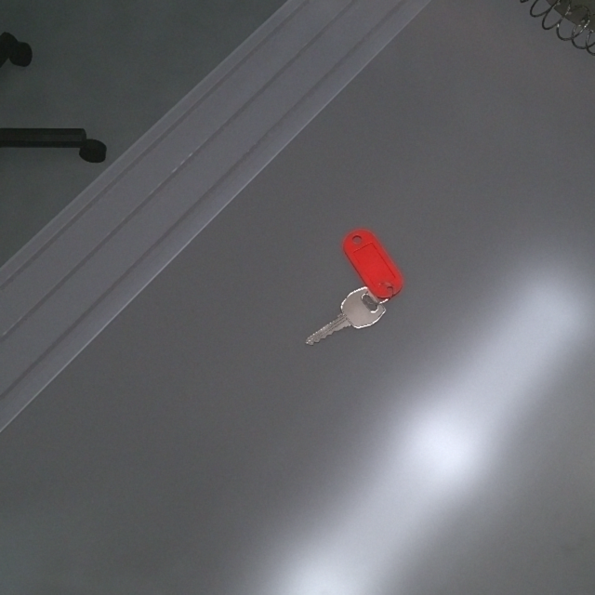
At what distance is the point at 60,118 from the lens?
1479 mm

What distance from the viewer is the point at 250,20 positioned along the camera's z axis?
5.021 ft

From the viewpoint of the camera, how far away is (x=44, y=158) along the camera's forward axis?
56.74 inches

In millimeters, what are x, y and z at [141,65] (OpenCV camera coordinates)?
(-368, -548, 1514)

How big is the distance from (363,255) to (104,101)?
4.140ft

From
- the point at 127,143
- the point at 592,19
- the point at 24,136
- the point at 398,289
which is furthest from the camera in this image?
the point at 127,143

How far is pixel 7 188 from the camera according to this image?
1.421m

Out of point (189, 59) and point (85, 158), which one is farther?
point (189, 59)

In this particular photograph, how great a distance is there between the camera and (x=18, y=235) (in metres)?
1.371

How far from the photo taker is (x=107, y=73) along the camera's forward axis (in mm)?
1515

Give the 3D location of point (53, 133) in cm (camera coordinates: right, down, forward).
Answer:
(-50.9, -34.2, 133.6)

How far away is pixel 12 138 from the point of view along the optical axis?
1.335m

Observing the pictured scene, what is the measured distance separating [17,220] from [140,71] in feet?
1.490

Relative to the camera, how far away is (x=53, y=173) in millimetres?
1423

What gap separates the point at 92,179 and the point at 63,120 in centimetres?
18.9

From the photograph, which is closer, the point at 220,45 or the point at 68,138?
the point at 68,138

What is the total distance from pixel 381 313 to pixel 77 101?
1.327m
